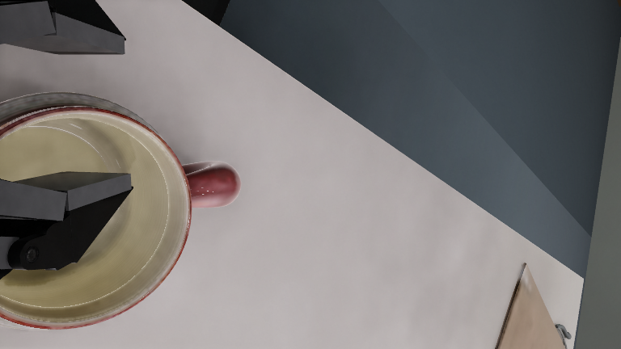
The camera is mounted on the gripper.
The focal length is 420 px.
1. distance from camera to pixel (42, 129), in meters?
0.210 meters
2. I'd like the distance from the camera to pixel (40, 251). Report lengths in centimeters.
11.1 centimeters
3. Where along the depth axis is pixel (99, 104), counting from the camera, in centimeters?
16.4 centimeters
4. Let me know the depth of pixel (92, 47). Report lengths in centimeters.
13.5 centimeters
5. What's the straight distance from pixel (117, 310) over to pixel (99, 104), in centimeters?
7.9 centimeters
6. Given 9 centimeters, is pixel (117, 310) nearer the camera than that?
No
